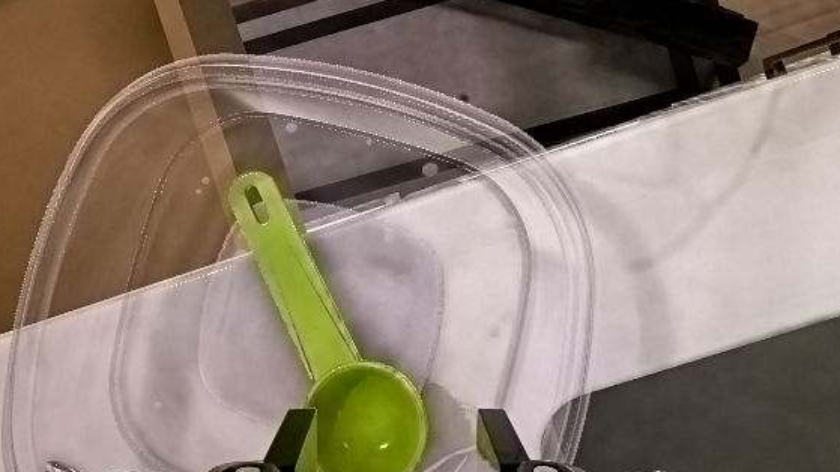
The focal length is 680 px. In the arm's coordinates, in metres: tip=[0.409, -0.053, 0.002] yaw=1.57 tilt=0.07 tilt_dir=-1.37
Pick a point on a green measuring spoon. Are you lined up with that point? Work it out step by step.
Green measuring spoon: pixel (368, 421)
Where the gripper would land: (408, 364)
Gap right in the picture ≈ -0.014 m
Gap up in the picture ≈ -0.019 m
Picture right, in the arm's axes = (cos(yaw), sin(yaw)) = (cos(1.57), sin(1.57)) = (0.001, 1.000)
Picture up, in the arm's axes = (-sin(yaw), cos(yaw)) = (-1.000, 0.001)
Move = gap right · picture right + gap up · picture up = -0.014 · (0.001, 1.000) + (-0.019) · (-1.000, 0.001) = (0.019, -0.014) m
Target = tip + move = (0.409, -0.053) + (0.019, -0.014) = (0.428, -0.067) m
Length of the move = √(0.019² + (-0.014)²) = 0.024 m
Lined up (within 0.02 m)? 0.024 ≥ 0.02, so no
